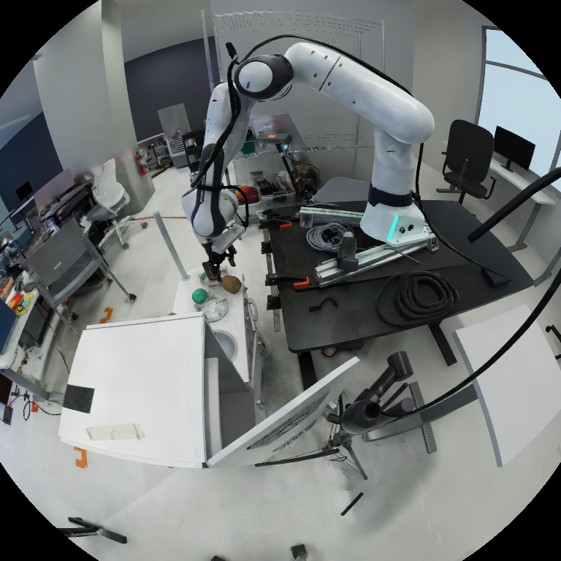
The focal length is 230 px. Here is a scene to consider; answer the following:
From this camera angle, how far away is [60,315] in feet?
3.337

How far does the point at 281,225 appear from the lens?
29.28 inches

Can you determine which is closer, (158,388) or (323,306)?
(158,388)

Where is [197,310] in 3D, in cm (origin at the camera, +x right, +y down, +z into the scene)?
(-32.4, 11.6, 85.6)

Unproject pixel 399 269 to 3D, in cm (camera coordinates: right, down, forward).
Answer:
(33.6, -3.0, 59.2)

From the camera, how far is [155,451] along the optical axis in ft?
0.726

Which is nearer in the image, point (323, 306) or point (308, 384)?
point (323, 306)

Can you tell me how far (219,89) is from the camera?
0.388m

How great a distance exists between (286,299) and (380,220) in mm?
329

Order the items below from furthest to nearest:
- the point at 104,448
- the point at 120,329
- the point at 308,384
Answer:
1. the point at 308,384
2. the point at 120,329
3. the point at 104,448

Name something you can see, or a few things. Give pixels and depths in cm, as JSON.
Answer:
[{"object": "light gray office chair", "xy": [108, 177], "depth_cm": 168.3}, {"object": "door", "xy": [258, 437], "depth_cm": 22.3}]

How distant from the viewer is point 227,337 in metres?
0.795

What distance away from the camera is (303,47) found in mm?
302

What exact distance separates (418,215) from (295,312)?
1.439 feet

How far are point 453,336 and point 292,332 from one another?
47.0cm

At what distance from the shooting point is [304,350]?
0.468 m

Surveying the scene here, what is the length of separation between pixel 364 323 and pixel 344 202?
1.876 ft

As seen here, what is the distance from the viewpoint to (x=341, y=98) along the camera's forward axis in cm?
38.0
